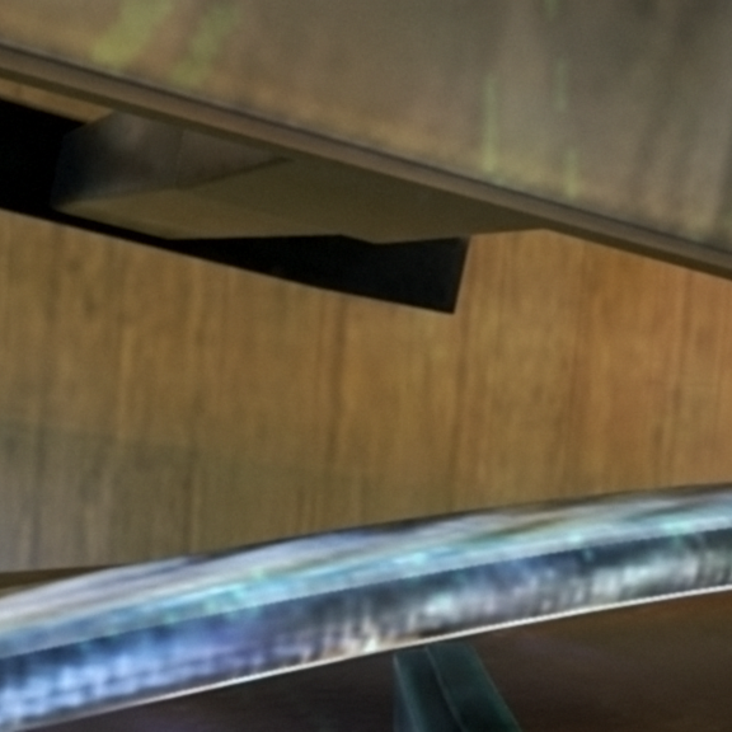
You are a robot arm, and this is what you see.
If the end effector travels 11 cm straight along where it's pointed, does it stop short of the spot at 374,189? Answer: yes
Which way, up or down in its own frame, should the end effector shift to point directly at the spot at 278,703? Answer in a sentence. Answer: It's down.
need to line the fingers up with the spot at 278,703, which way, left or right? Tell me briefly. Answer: From what I can see, left.
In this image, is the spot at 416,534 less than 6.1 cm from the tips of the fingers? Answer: yes
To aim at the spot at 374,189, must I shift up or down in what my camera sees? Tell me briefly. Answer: Up.
